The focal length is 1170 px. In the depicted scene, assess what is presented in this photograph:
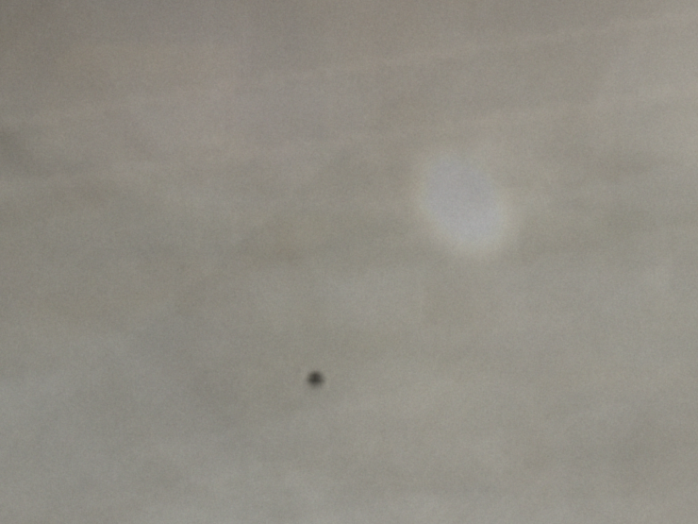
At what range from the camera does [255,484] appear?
25.2cm

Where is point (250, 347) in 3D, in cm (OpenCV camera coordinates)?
(-2.0, 1.7, 23.9)

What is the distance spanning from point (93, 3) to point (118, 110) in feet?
0.065

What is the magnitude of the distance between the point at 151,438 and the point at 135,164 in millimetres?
60

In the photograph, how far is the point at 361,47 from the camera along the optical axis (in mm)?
213

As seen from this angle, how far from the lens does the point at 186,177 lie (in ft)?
0.740

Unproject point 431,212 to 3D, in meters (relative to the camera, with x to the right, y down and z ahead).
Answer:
(0.016, -0.009, 0.224)

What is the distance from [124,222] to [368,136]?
51mm

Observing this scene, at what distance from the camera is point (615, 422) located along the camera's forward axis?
240 mm

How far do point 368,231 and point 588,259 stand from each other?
0.142ft

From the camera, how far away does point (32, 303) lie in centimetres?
23.8

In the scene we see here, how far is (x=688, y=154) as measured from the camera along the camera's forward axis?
0.216 m

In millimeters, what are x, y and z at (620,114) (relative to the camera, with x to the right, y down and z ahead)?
(50, -27, 214)

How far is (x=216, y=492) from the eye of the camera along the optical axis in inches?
9.97

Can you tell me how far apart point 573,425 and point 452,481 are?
29mm

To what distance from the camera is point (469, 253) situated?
0.745 feet

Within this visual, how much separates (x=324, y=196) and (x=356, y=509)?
0.072 meters

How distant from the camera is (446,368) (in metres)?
0.237
